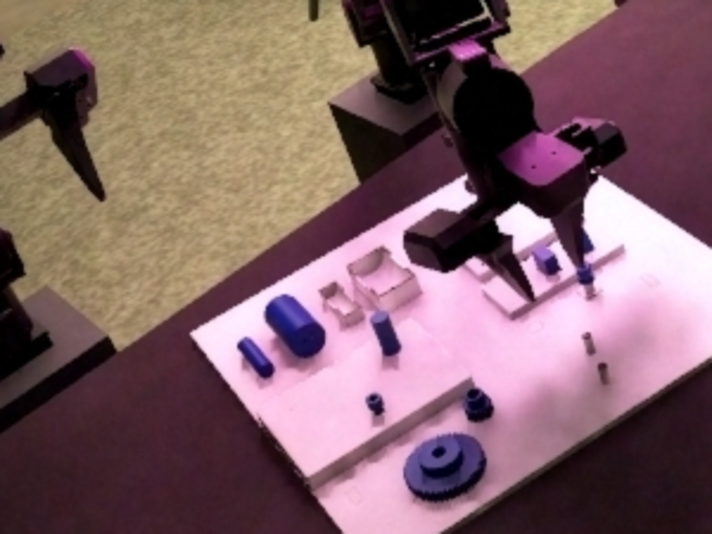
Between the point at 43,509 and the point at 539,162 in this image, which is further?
the point at 43,509

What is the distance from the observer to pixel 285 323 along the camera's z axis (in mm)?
1282

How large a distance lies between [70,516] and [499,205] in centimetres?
43.1

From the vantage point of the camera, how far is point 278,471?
3.923 ft

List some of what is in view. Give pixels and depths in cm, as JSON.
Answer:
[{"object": "large blue gear", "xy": [454, 456], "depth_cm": 110.2}, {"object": "blue large cylinder", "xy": [281, 321], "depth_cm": 128.9}]

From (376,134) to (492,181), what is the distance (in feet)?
1.66

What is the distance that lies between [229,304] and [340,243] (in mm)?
119

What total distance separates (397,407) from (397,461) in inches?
1.89

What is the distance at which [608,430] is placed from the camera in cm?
110.8

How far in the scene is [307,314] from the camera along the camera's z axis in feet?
4.22

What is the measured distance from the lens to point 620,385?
1.13 metres

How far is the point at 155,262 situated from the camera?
3.05 metres

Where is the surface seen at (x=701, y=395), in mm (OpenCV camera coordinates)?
(258, 96, 1104)

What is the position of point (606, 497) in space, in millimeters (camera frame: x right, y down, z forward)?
(178, 164, 1057)

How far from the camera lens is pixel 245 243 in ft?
9.85

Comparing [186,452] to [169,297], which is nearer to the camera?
[186,452]

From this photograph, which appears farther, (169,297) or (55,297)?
(169,297)

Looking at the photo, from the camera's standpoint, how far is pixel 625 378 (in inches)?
44.76
